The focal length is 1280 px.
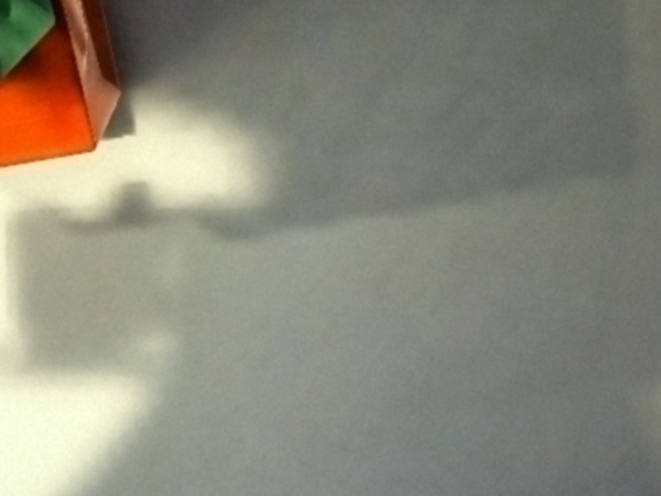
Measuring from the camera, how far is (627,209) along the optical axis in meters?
0.317

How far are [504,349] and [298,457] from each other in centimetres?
6.0

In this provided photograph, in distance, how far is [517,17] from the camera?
300mm

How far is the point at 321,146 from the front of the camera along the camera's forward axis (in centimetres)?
30.7

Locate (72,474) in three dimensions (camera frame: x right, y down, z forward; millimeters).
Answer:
(-68, 59, 332)

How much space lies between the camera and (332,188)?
311mm

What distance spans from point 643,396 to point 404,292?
6.8 centimetres

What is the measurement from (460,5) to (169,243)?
9.0 cm

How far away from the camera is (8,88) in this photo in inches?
9.74

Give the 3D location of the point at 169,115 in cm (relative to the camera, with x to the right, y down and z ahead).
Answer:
(-3.8, -3.1, 30.3)

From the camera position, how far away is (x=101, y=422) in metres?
0.328

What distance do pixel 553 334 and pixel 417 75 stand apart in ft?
0.248

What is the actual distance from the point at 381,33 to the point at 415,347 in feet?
0.263

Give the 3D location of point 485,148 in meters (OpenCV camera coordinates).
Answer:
(0.037, -0.024, 0.310)

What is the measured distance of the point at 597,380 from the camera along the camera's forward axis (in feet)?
1.088

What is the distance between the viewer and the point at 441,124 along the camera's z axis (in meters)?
0.307

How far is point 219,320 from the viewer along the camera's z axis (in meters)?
0.320
